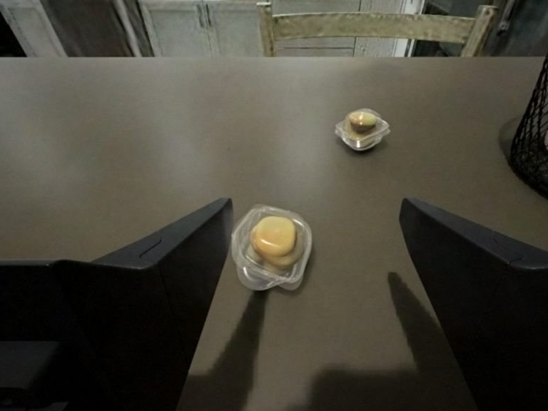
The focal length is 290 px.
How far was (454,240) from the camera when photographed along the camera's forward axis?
7.6 centimetres

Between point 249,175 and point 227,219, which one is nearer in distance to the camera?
point 227,219

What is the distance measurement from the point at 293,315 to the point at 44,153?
10.16 inches

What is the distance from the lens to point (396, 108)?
0.310m

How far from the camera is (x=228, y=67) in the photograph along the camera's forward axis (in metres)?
0.418

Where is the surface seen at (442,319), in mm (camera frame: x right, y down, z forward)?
(50, 34, 83)

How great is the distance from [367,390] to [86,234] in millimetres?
183

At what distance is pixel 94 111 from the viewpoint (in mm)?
324

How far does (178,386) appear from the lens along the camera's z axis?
77 millimetres

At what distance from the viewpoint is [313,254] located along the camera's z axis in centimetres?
17.3

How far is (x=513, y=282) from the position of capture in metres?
0.057

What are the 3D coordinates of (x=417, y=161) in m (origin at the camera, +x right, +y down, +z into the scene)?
(0.121, -0.037, 0.237)

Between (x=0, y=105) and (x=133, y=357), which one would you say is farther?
(x=0, y=105)

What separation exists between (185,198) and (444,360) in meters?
0.181

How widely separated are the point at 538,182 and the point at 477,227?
0.196 meters

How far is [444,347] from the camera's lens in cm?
13.0

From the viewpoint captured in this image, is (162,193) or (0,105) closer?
(162,193)
